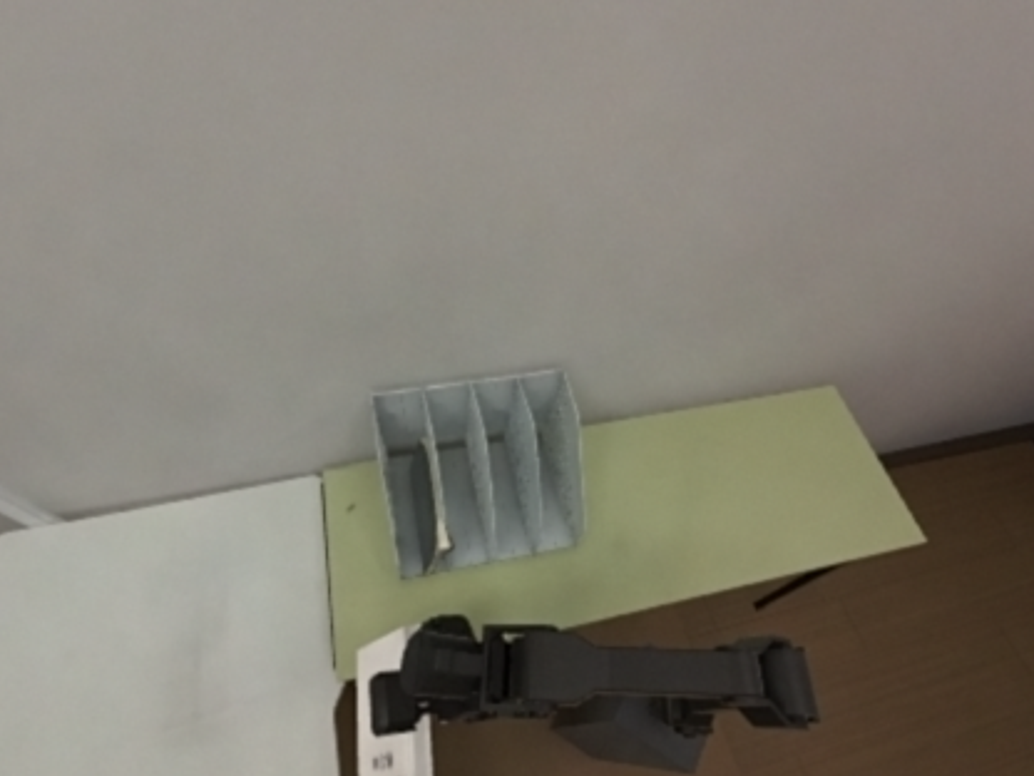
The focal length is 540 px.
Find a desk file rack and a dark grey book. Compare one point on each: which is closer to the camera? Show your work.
Desk file rack: at (518, 506), depth: about 106.6 cm
Dark grey book: at (433, 508), depth: about 90.4 cm
Depths: 90.4 < 106.6
Answer: dark grey book
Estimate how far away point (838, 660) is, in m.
1.674
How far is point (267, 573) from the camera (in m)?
0.981
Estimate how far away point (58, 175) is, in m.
0.499
